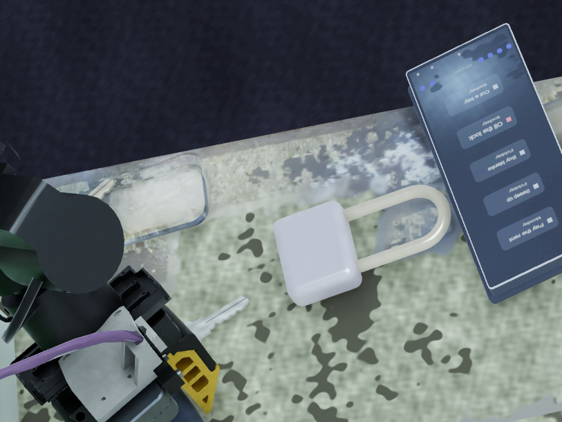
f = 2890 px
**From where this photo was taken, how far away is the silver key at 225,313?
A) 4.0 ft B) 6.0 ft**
B

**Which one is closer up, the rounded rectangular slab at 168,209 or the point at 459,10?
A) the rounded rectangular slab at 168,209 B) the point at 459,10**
A

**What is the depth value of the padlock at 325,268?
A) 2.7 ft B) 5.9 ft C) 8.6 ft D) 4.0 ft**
B

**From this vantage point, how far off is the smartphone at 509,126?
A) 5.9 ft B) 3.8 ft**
A

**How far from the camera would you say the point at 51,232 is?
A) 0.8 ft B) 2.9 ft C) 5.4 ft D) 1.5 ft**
C

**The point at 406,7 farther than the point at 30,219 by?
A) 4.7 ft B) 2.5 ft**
B

